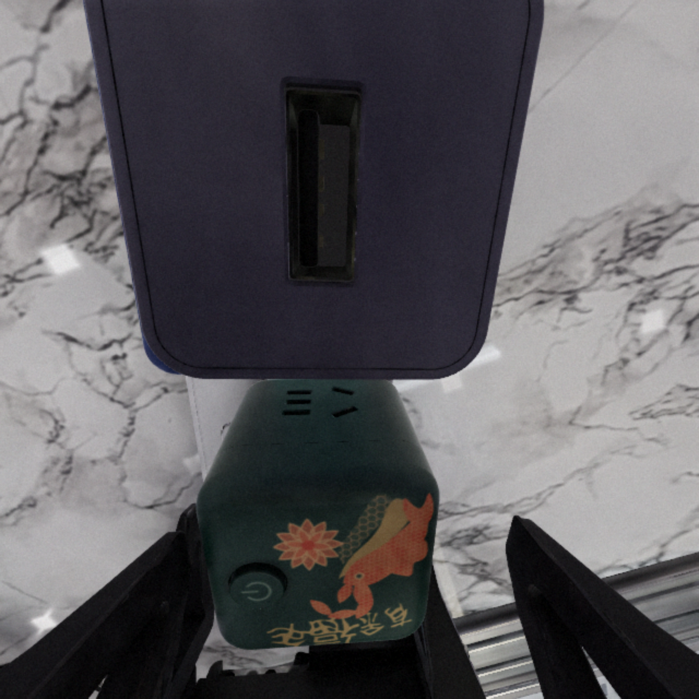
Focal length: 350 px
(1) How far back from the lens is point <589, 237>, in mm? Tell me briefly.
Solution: Maybe 148 mm.
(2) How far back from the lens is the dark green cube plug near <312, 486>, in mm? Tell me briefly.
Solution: Maybe 76 mm.
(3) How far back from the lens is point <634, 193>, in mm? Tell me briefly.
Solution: Maybe 143 mm.
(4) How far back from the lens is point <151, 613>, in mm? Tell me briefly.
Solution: Maybe 74 mm.
